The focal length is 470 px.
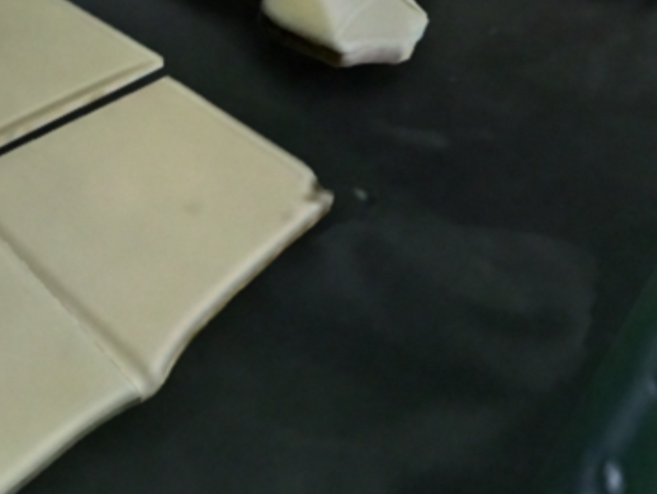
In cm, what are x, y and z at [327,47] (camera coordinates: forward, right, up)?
(11.1, -0.4, 4.3)

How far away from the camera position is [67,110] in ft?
0.279

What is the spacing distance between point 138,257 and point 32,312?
0.017 m

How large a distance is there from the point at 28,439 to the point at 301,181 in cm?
6.0

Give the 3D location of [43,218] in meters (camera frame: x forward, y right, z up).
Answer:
(0.065, -0.046, 0.005)

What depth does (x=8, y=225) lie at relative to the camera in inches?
2.43

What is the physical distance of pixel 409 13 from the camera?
0.123 m

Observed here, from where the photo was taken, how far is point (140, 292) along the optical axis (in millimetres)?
62

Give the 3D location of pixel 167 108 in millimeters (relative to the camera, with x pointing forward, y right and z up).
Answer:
(91, -34, 28)

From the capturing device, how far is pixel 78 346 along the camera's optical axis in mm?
54

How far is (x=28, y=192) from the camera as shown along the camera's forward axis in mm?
67

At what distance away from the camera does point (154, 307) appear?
61mm

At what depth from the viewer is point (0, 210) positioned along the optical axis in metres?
0.063

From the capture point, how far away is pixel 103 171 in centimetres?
7.5
